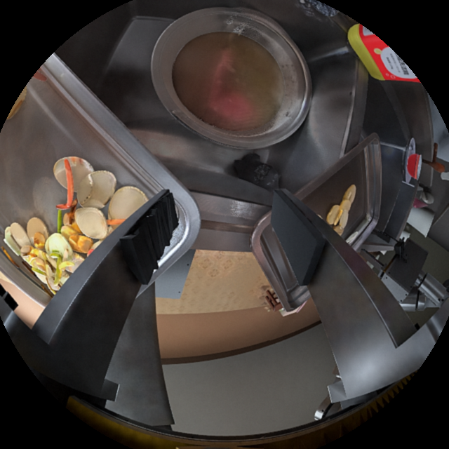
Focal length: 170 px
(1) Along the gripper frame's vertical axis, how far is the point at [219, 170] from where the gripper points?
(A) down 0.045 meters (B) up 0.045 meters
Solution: A
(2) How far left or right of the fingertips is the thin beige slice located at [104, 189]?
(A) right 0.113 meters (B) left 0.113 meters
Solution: B
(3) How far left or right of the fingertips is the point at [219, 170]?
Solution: left 0.015 meters
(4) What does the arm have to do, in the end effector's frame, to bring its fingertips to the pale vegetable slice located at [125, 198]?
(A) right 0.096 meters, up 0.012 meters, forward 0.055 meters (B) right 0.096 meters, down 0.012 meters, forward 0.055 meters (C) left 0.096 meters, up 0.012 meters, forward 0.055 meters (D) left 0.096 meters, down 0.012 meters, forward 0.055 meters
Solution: D
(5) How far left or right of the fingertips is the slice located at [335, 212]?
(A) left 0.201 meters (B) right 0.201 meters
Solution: B
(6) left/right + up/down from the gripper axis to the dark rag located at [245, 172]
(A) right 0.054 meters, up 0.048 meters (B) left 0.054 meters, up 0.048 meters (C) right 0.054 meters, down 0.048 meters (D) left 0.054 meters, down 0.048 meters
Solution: C
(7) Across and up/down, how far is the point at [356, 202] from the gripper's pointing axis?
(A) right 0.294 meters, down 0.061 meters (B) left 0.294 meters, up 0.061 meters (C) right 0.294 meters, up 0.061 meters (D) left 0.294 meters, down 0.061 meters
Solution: A
